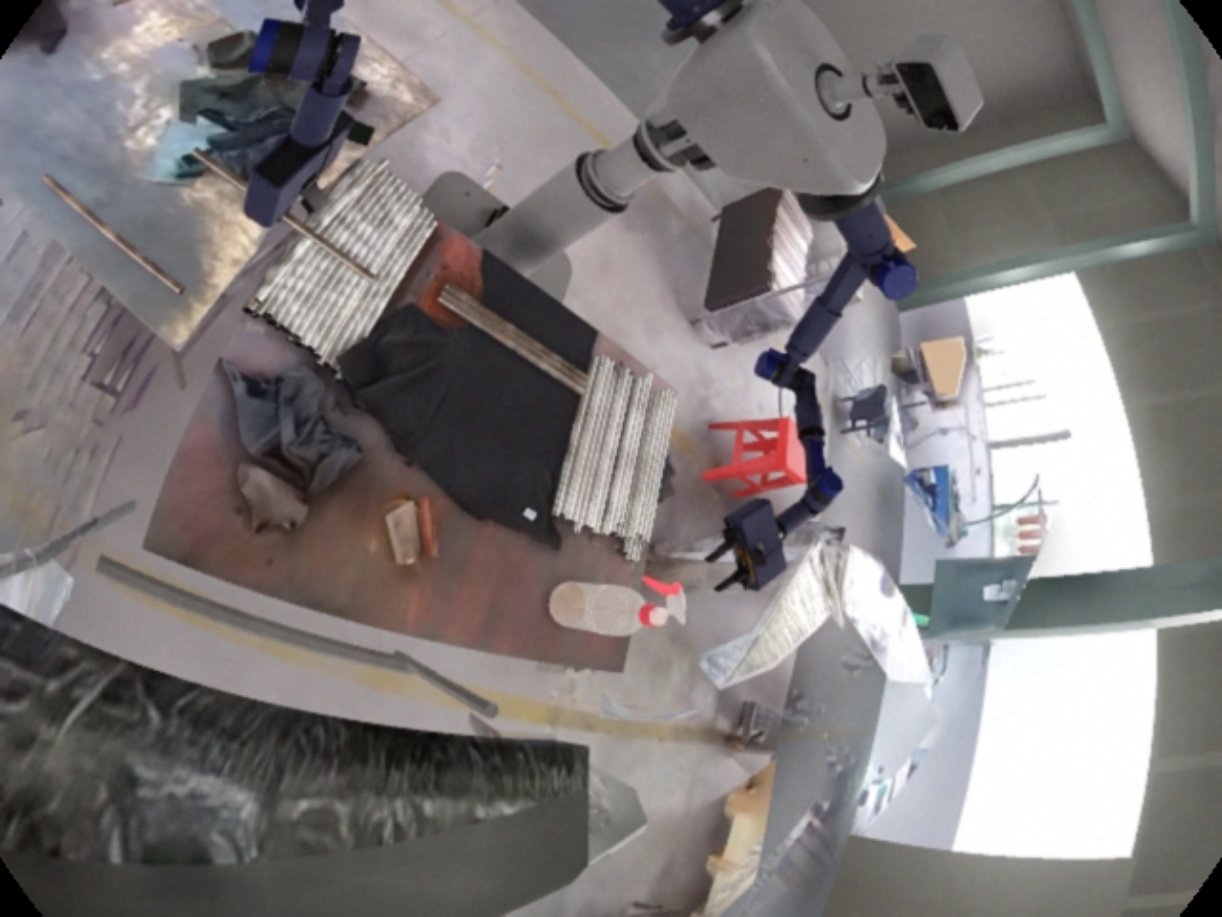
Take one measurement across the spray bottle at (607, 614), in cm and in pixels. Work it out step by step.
Real size ≈ 8.3 cm
Opposite edges: (604, 634), (612, 585)
Size in pixels = √((612 − 604)² + (634 − 585)²) = 50 px
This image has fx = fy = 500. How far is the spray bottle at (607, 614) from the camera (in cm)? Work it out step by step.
Depth = focal length × real size / size in pixels = 500 × 8.3 / 50 = 83.0 cm
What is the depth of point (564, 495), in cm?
94.3
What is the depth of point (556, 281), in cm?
151.6
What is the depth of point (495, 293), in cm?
89.6
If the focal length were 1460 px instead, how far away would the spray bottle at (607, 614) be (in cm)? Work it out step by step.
Depth = focal length × real size / size in pixels = 1460 × 8.3 / 50 = 242.4 cm
